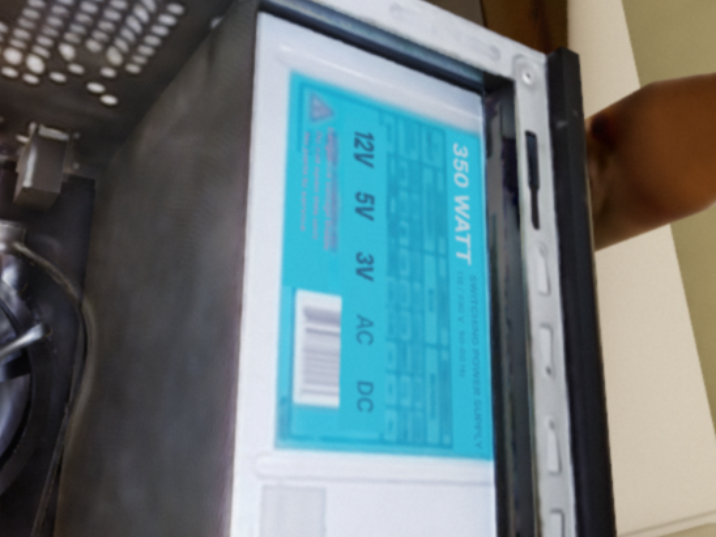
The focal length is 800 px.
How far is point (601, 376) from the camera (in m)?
0.21
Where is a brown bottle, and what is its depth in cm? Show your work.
Position in the image: (674, 136)
Edge pixels: (660, 81), (709, 208)
Size in the image = √((709 - 660)² + (208 - 81)²) = 136 px
Actual size ≈ 6.5 cm
Distance from the camera = focal length · actual size / size in the image = 800 · 6.5 / 136 = 38.2 cm
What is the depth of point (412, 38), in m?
0.21
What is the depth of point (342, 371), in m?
0.18
